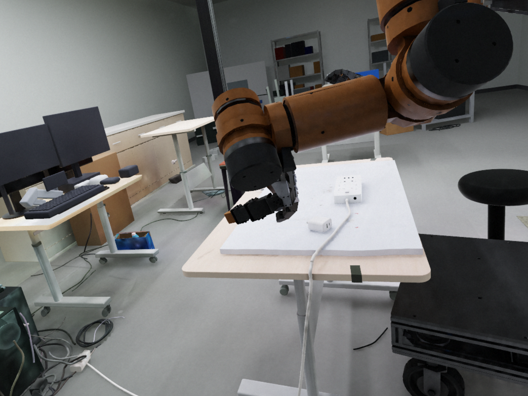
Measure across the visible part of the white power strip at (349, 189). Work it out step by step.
Physical size ≈ 8.6 cm
Edges: (334, 189), (361, 189)
Size in pixels = 361 - 334 = 27 px
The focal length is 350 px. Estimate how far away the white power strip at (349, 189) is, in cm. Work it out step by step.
Distance = focal length × physical size / size in pixels = 350 × 8.6 / 27 = 111.5 cm
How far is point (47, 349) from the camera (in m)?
1.757
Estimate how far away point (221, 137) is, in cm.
51.0
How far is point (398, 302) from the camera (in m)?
1.039
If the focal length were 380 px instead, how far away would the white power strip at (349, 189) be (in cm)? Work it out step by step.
Distance = focal length × physical size / size in pixels = 380 × 8.6 / 27 = 121.0 cm
